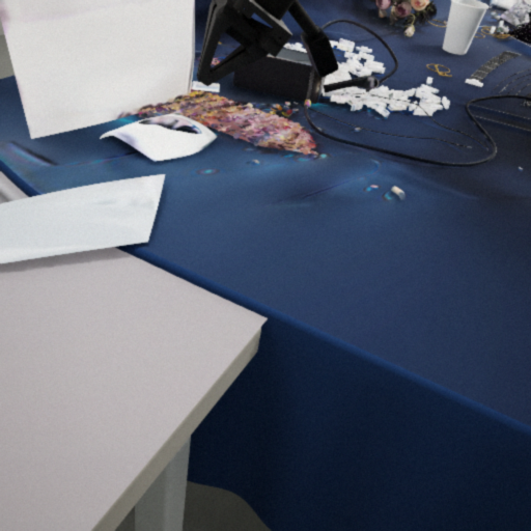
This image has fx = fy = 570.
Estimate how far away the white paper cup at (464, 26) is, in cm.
101.5
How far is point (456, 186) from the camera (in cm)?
66.9
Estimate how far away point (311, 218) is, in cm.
56.9
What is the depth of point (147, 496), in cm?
52.4
